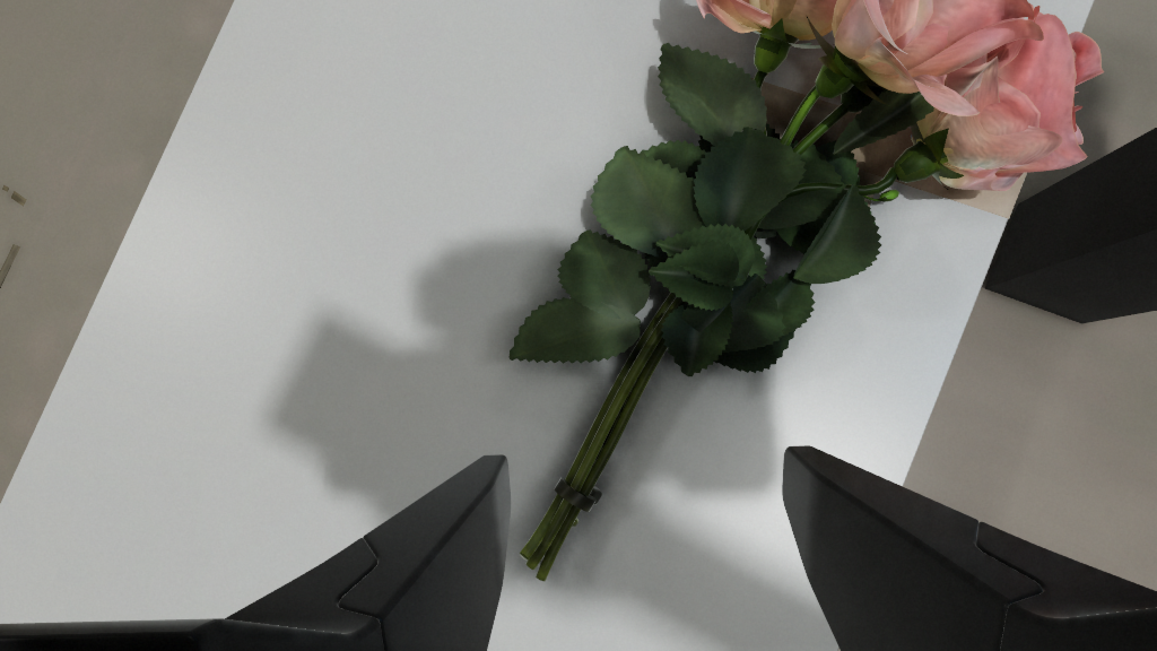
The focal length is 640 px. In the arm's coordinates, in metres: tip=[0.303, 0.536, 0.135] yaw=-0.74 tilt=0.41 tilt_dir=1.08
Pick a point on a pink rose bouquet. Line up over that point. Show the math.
Pink rose bouquet: at (923, 58)
Where the gripper would land: (660, 429)
Error right in the image ≈ 0.093 m
Error up in the image ≈ 0.123 m
Image right, in the arm's axes = (cos(yaw), sin(yaw)) = (cos(-0.74), sin(-0.74)) = (0.738, -0.674)
Image up, in the arm's axes = (-sin(yaw), cos(yaw)) = (0.674, 0.738)
Move = error right * image right + error up * image up = 0.093 * (0.738, -0.674) + 0.123 * (0.674, 0.738) = (0.152, 0.028) m
New position = tip + move = (0.303, 0.536) + (0.152, 0.028) = (0.455, 0.564) m
Length of the move = sqrt(0.152^2 + 0.028^2) = 0.155 m
Lined up to begin with (within 0.02 m)? 0.155 >= 0.02, so no
